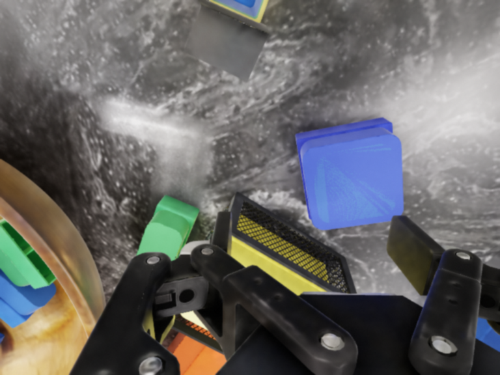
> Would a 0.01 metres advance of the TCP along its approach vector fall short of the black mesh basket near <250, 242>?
yes
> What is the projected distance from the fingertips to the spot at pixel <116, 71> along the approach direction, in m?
0.083 metres
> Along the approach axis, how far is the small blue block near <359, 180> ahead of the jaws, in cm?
3.4 centimetres
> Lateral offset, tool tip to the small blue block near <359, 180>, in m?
right by 0.039 metres
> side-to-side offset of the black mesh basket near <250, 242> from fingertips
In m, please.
left by 0.031 metres
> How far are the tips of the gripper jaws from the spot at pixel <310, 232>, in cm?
9.4 centimetres
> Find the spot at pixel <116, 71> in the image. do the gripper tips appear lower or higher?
lower
